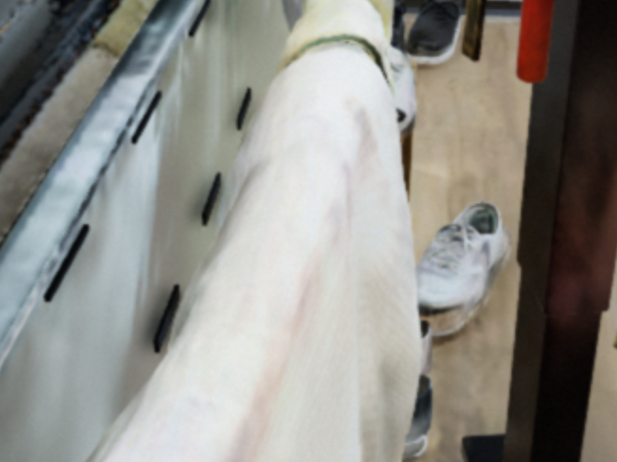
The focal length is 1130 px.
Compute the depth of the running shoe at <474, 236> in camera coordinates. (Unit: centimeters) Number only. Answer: 170.6
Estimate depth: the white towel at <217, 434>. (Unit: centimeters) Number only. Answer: 27.4
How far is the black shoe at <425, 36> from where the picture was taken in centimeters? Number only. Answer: 240.3
